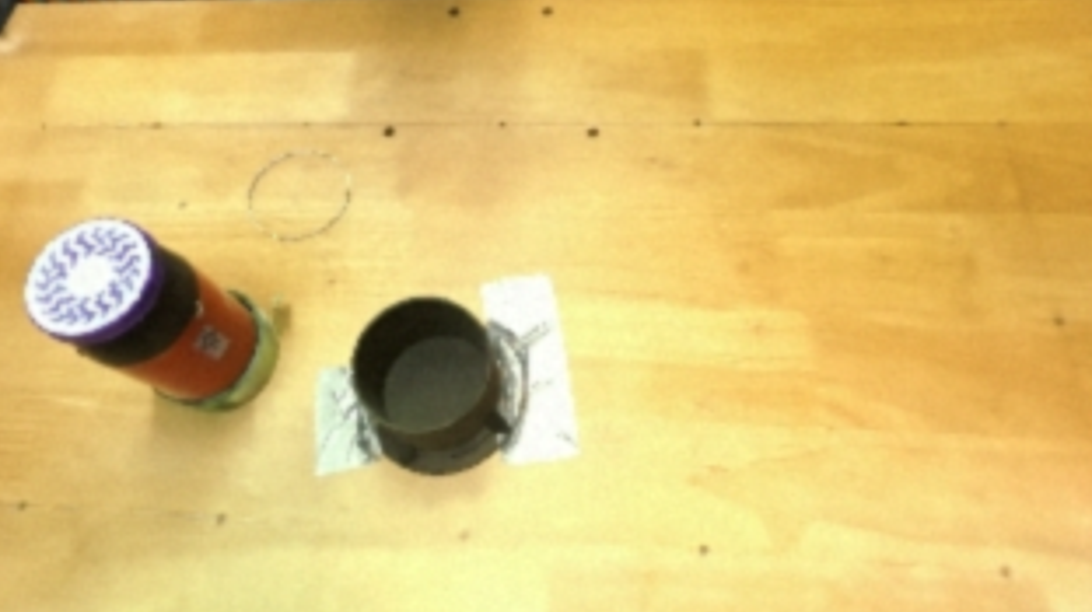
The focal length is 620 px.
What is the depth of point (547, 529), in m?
0.364
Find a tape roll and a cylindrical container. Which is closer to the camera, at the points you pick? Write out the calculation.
Tape roll: pixel (236, 396), depth ≈ 39.5 cm
Cylindrical container: pixel (183, 319), depth ≈ 32.5 cm
Depths: 32.5 < 39.5
Answer: cylindrical container
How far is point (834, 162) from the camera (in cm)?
44.0
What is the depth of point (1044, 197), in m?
0.416
